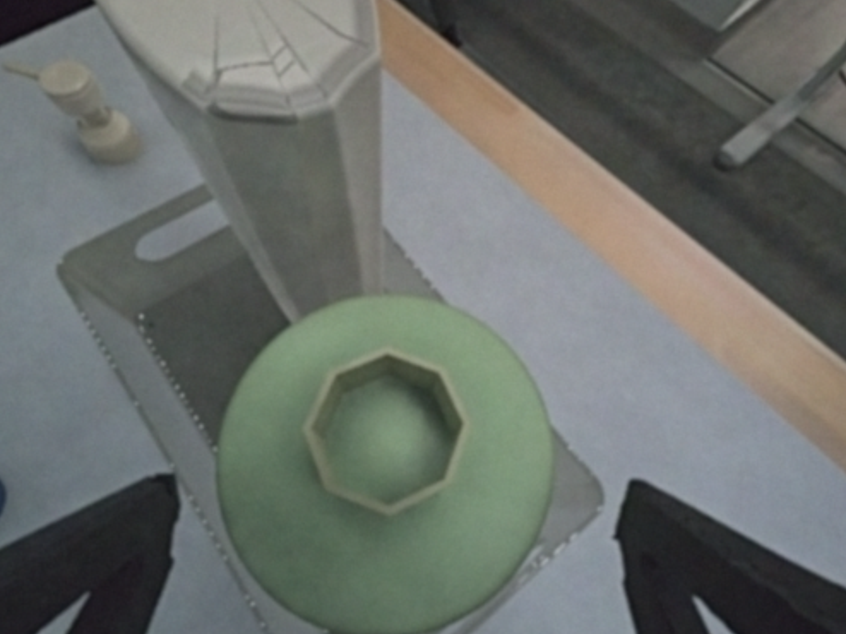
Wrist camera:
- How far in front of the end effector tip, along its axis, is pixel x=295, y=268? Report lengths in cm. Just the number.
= 7.7
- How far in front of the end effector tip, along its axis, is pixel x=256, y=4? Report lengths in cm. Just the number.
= 5.0
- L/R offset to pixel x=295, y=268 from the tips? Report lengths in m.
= 0.036 to the left
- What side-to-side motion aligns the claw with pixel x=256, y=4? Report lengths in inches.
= 1.2 to the left
